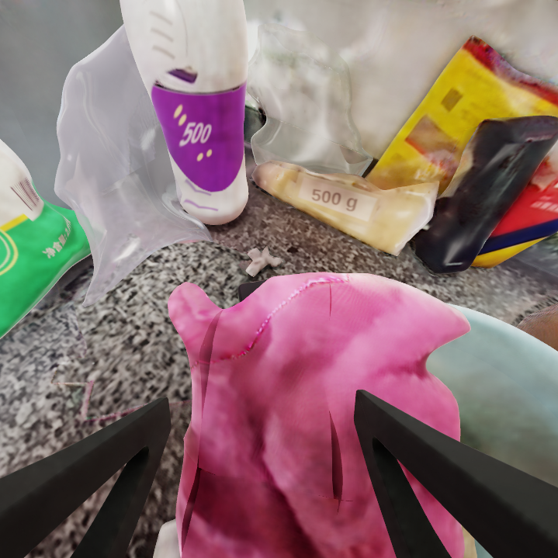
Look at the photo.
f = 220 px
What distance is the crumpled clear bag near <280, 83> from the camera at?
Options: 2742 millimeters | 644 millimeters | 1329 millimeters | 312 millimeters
312 millimeters
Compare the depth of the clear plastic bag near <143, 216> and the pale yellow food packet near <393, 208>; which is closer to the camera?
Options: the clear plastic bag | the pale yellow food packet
the clear plastic bag
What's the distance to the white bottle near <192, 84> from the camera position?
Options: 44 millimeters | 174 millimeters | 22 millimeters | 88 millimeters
174 millimeters
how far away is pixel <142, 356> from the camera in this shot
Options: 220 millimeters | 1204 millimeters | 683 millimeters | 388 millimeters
220 millimeters
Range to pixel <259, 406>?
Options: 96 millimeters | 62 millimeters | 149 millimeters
96 millimeters
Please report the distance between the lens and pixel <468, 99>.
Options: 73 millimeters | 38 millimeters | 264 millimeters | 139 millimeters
264 millimeters
